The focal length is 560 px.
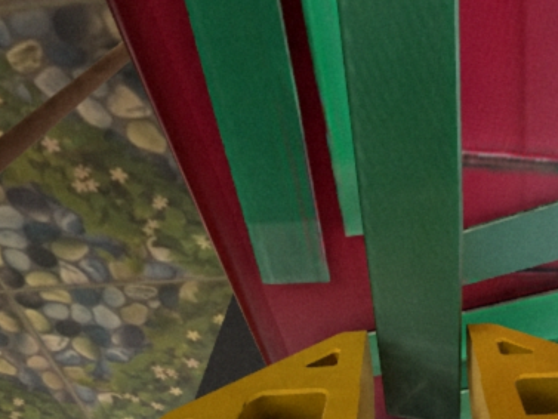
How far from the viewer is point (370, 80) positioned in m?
0.069

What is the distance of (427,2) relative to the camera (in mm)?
60

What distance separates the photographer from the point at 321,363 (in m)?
0.086

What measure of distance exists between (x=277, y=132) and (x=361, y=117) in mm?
44

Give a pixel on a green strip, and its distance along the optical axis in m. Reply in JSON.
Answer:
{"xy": [394, 159], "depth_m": 0.073}

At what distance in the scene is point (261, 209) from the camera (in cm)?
12.7

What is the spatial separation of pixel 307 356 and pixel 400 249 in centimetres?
2.2

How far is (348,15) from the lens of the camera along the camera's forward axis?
0.066m

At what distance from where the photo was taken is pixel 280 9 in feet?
0.329

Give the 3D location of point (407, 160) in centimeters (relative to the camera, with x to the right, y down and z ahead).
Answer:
(1.7, -0.7, 7.2)

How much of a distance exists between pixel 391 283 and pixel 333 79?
0.042 metres

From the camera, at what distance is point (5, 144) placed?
46.5 centimetres

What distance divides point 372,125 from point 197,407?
1.69 inches

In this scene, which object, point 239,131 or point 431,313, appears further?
point 239,131

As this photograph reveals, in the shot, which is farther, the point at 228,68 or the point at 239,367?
the point at 239,367

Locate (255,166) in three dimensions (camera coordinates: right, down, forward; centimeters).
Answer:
(-0.4, -0.9, 12.1)

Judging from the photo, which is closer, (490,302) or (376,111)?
(376,111)

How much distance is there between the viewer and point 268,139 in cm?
11.6
